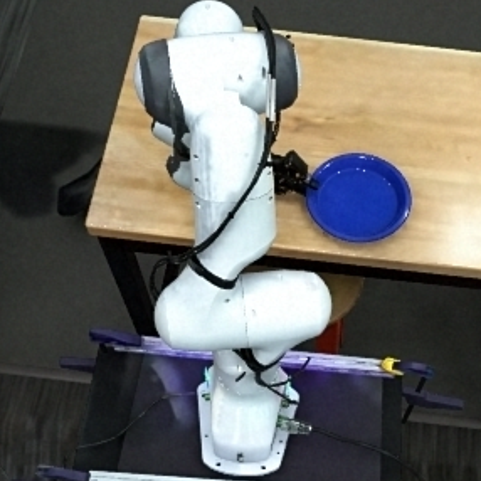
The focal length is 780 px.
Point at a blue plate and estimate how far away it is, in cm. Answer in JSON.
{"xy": [348, 197], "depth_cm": 165.1}
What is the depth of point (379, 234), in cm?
158.9
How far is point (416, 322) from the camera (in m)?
2.66
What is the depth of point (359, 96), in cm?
176.7
